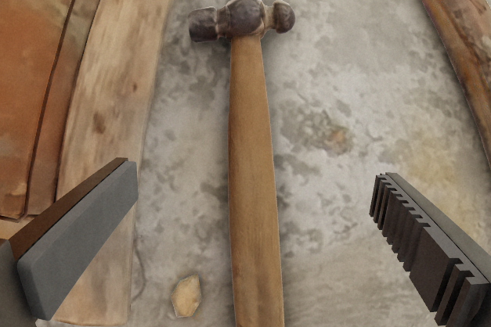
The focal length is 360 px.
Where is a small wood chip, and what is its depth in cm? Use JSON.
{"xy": [183, 292], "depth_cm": 24.4}
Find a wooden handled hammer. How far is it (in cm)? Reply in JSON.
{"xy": [254, 217], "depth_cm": 22.9}
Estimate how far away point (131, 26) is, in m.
0.230
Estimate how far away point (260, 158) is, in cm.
23.1
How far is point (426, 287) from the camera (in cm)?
6.2
